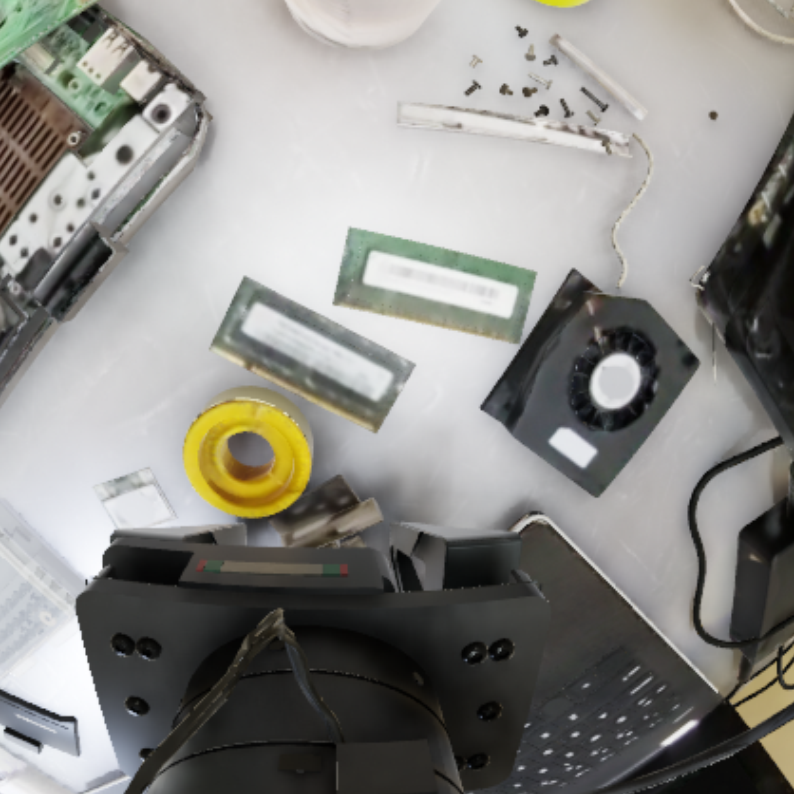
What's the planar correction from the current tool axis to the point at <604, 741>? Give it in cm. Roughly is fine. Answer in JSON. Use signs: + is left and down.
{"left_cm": -17, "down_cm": 16}

